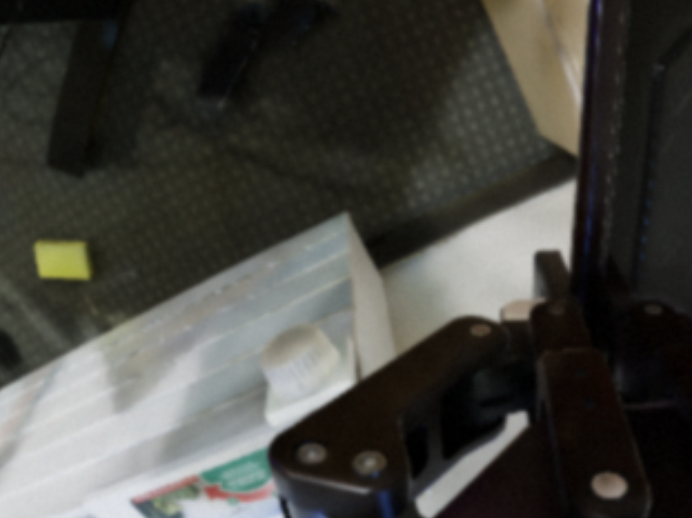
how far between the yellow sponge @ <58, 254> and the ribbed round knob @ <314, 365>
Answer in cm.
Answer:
78.8 centimetres
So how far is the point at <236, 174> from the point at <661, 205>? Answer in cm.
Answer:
89.2 centimetres
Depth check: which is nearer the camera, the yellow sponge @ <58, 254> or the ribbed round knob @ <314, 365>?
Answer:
the ribbed round knob
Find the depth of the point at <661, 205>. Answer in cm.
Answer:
16.7 centimetres
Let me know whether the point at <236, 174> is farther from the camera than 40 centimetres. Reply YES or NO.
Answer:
YES
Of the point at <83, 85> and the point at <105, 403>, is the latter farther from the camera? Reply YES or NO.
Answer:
NO
